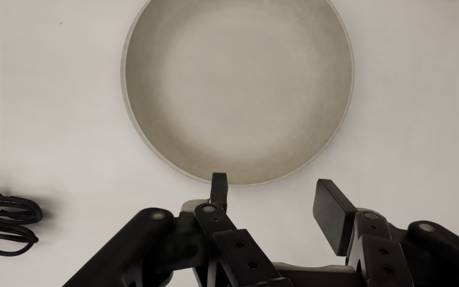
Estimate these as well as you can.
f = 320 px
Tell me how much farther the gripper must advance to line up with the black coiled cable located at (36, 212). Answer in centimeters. 11.3 cm.
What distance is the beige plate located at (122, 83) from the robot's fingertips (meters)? 0.190 m.
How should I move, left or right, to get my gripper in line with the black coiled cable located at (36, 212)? Left.
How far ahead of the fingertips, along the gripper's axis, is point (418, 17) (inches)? 9.5 in.
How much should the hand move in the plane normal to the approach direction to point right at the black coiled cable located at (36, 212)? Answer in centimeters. 19.7 cm left and 7.2 cm down.
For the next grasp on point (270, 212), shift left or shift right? Right.
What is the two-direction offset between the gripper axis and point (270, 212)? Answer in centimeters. 2.8 cm right and 9.9 cm down.
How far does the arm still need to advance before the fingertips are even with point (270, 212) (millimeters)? 157 mm.
